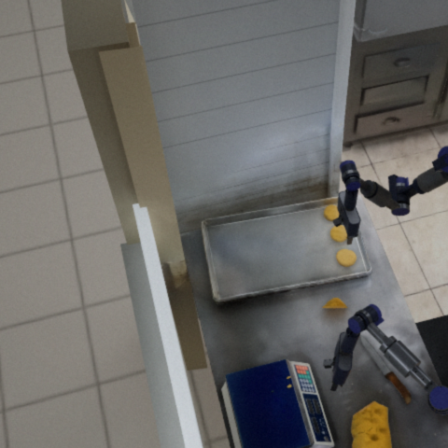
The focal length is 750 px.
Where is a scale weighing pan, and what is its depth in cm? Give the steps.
Pixel: (266, 419)
Edge pixels: (234, 419), (302, 402)
Apparent size = √((302 − 234)² + (419 − 402)²) = 70 px
True size ≈ 23.8 cm
Depth = focal length × true size ÷ apparent size = 750 × 23.8 ÷ 70 = 255.0 cm
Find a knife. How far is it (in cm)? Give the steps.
Pixel: (393, 378)
Edge pixels: (361, 340), (410, 401)
Apparent size = √((410 − 361)² + (401 − 340)²) = 78 px
True size ≈ 29.3 cm
Depth = focal length × true size ÷ apparent size = 750 × 29.3 ÷ 78 = 281.7 cm
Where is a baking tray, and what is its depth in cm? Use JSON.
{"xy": [241, 256], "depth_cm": 301.6}
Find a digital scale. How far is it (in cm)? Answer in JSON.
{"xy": [321, 434], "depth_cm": 258.6}
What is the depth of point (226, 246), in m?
3.04
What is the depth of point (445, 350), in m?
3.35
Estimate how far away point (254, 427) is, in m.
2.53
